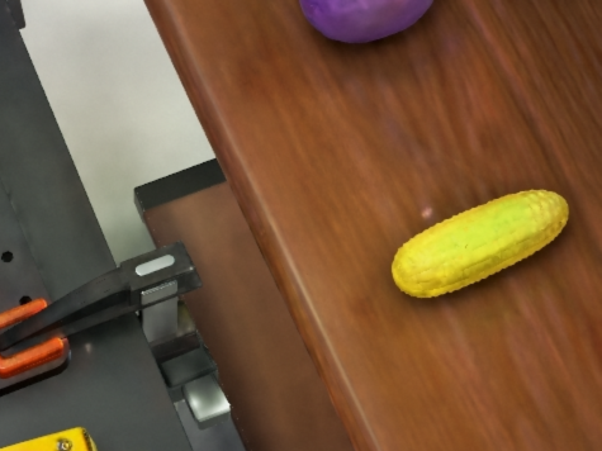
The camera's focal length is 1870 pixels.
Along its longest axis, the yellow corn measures 0.09 meters.
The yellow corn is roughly 0.03 meters across.
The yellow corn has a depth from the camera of 0.88 meters.
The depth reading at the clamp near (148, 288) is 0.88 meters.
